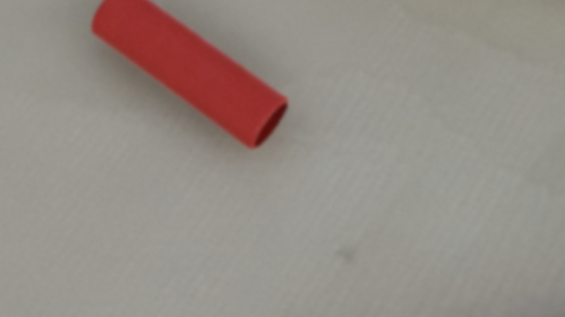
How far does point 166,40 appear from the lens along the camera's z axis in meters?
0.149

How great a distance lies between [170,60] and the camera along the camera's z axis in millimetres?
149

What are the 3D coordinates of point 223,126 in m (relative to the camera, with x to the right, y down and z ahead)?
(-0.008, -0.004, 0.149)

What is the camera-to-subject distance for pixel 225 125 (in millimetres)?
149

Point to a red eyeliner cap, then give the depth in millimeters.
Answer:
(136,14), 150 millimeters

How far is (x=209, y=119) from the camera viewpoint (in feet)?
0.494

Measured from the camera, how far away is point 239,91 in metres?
0.147

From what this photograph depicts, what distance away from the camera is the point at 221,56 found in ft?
0.491

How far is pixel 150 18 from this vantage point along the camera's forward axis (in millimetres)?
150

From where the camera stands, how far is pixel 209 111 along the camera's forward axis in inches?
5.85
